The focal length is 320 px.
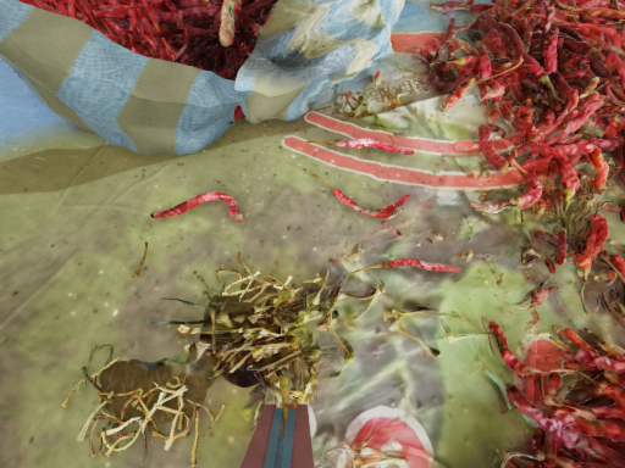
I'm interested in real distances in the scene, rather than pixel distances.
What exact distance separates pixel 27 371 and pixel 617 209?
0.556 meters

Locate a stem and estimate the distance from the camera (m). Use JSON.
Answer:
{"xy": [283, 382], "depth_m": 0.116}

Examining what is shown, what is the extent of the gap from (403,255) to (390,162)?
112 mm

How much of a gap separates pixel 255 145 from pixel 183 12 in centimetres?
18.0

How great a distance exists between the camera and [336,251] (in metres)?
0.313

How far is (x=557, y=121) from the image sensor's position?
36.5 cm

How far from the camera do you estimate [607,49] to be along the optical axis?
372 millimetres

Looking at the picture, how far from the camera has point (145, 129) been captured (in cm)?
34.1

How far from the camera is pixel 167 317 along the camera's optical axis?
0.284 meters

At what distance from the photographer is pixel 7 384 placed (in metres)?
0.261

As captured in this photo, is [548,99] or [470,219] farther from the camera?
[548,99]

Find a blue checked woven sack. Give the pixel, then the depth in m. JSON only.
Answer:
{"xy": [322, 38], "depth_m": 0.363}

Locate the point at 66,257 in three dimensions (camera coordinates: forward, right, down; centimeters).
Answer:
(31.2, -23.7, 2.3)

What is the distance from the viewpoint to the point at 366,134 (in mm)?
379

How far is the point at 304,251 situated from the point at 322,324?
72 mm

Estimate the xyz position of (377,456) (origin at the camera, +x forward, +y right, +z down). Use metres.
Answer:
(0.230, 0.046, 0.158)

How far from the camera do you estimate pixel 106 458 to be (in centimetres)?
23.6

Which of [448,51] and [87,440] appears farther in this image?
[448,51]

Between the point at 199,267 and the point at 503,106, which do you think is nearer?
the point at 199,267
